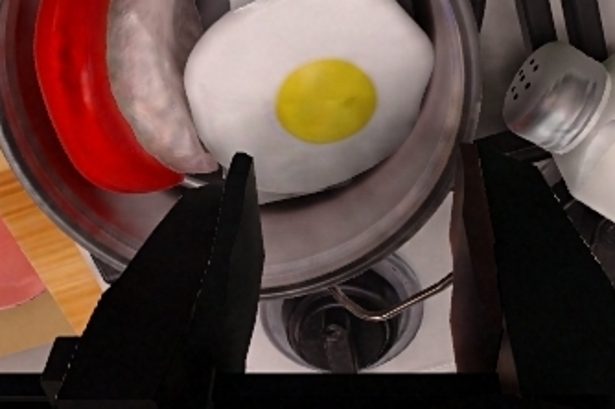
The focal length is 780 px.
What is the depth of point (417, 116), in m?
0.172
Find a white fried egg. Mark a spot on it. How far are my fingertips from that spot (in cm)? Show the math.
Where the fingertips would meet: at (357, 209), depth ≈ 12.7 cm
White fried egg: at (275, 72), depth ≈ 15.8 cm
Forward = object depth - fingertip depth = 15.8 - 12.7 = 3.1 cm
Right of the fingertips ≈ -1.7 cm
Down from the fingertips ≈ -2.5 cm
Distance = √(forward² + right² + down²) = √(3.1² + (-1.7)² + (-2.5)²) = 4.3 cm
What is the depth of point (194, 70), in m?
0.157
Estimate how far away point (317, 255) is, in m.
0.172
